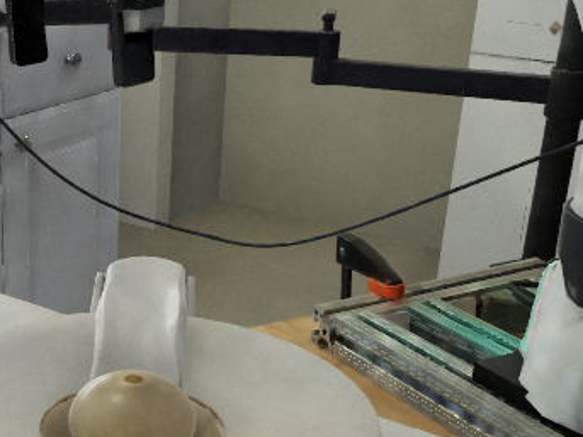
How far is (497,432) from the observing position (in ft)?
2.867

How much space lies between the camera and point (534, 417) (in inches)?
34.07

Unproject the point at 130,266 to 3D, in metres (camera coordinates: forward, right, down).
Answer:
(0.321, -0.046, 0.013)

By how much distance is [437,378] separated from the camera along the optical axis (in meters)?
0.904

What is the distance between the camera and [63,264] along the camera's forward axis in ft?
7.021

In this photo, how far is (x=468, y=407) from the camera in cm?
88.0

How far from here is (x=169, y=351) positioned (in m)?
0.267

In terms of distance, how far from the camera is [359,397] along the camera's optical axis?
253mm

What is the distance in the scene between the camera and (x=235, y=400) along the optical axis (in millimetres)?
254

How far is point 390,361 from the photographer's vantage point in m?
0.948

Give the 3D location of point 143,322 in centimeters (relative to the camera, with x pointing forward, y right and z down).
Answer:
(28.1, -3.7, 2.6)
